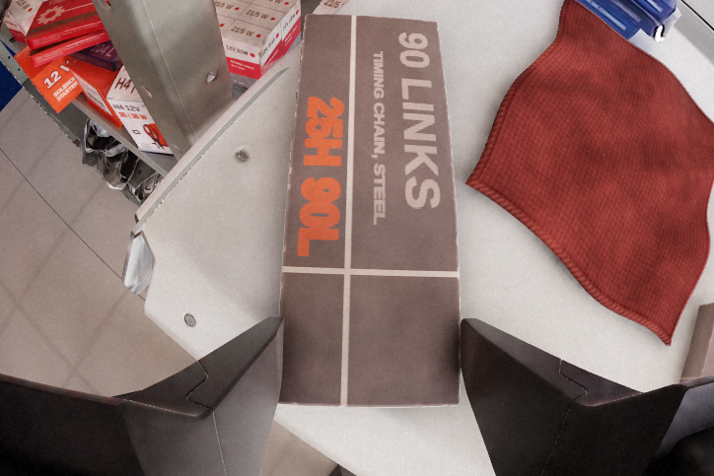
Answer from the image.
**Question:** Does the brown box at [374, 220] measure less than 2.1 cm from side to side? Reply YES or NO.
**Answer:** NO

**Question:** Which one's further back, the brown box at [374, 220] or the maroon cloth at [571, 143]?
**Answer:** It would be the maroon cloth.

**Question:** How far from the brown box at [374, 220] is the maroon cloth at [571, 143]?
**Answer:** Looks like 10 cm.

